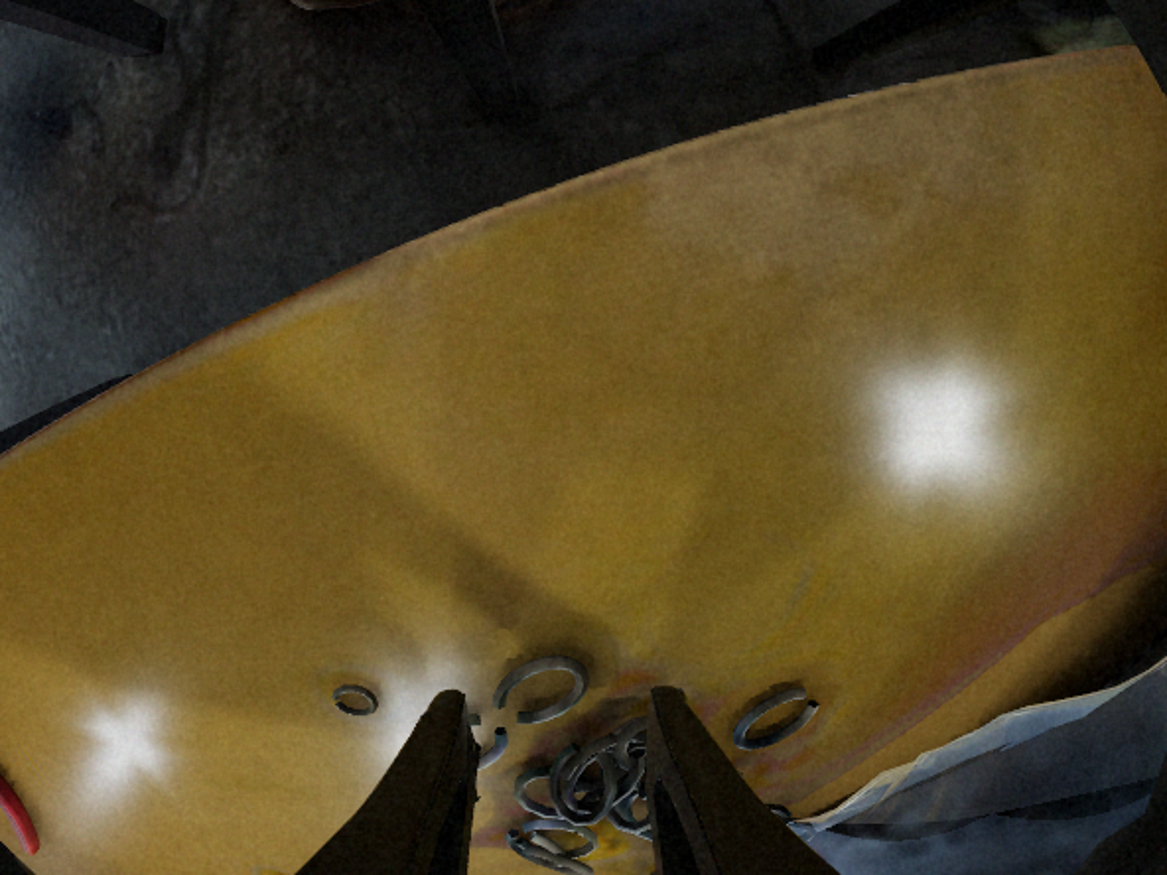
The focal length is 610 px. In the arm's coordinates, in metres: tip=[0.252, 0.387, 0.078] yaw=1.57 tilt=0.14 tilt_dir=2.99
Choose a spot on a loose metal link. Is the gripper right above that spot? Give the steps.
Loose metal link: pixel (580, 667)
Where the gripper would land: (556, 674)
Gap right in the image ≈ 0.004 m
Gap up in the image ≈ 0.004 m
Image right, in the arm's axes = (cos(yaw), sin(yaw)) = (cos(1.57), sin(1.57)) = (0.001, 1.000)
Image up, in the arm's axes = (-sin(yaw), cos(yaw)) = (-1.000, 0.001)
Move = gap right * image right + gap up * image up = 0.004 * (0.001, 1.000) + 0.004 * (-1.000, 0.001) = (-0.004, 0.004) m
Target = tip + move = (0.252, 0.387) + (-0.004, 0.004) = (0.248, 0.391) m
Distance to move = sqrt((-0.004)^2 + 0.004^2) = 0.006 m
Lined up (within 0.02 m)? 0.006 < 0.02, so yes
